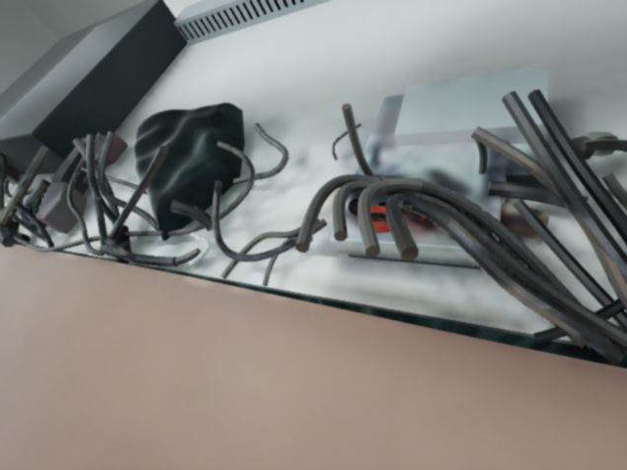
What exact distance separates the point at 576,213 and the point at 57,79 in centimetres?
68.1

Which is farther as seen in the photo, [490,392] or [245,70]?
[245,70]

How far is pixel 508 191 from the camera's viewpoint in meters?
0.196

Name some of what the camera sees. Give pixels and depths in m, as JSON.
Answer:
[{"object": "cables", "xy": [308, 234], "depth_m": 0.164}]

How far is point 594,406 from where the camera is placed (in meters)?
0.138

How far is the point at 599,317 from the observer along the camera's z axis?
14.8 cm

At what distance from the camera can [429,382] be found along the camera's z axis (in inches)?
6.59

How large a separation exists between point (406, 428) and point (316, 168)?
0.204 m

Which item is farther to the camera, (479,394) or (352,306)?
(352,306)

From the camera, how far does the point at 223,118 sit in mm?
369

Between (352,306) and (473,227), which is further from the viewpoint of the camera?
(352,306)

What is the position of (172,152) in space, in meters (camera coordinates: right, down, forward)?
(-0.132, -0.078, 0.362)

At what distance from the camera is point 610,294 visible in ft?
0.558

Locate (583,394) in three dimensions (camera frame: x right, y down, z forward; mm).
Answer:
(100, 59, 142)

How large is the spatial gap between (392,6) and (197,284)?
36.0cm

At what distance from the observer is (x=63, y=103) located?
1.598 ft

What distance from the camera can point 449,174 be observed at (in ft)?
0.730

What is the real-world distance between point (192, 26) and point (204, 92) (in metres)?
0.188
